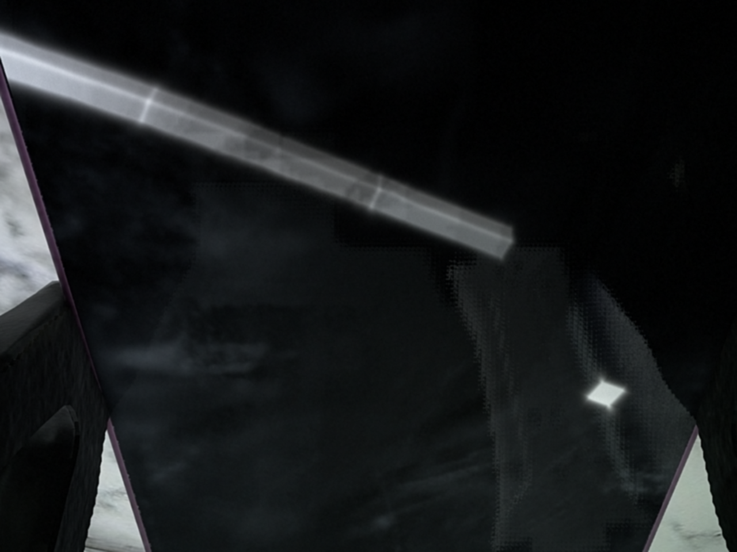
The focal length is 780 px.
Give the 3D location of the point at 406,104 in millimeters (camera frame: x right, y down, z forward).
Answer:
(3, -14, 66)

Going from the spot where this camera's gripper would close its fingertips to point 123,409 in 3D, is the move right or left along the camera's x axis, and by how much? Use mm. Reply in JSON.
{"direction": "left", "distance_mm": 33}

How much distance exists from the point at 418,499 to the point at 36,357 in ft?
0.17

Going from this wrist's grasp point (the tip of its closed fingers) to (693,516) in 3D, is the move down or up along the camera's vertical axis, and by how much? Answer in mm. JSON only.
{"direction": "down", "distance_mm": 56}

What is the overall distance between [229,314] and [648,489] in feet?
0.19

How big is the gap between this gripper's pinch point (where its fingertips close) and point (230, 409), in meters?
0.02

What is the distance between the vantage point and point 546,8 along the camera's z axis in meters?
0.06

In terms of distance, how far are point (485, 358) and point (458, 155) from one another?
2.6cm

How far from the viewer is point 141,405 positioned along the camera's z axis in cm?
9.0

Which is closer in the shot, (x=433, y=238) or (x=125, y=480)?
(x=433, y=238)

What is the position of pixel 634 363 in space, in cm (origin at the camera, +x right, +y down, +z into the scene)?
(2.9, 1.0, 8.5)

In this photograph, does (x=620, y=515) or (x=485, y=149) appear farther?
(x=620, y=515)

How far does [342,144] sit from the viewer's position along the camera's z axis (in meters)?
0.07

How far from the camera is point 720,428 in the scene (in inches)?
3.31

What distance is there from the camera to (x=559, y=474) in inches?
3.84

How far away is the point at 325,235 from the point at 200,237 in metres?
0.01

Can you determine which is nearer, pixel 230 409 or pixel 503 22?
pixel 503 22

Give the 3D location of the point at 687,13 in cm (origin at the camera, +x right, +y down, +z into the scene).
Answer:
(2.5, -2.0, 6.1)

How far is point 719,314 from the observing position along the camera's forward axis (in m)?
0.08

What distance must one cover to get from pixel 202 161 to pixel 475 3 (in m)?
0.03

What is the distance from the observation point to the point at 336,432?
9.3 cm

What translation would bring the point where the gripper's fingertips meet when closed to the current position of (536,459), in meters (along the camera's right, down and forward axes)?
(0.016, 0.017, 0.006)

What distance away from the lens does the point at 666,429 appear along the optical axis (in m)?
0.09

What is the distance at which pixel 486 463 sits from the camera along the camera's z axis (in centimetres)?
9.6

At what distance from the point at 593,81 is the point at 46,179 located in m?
0.05
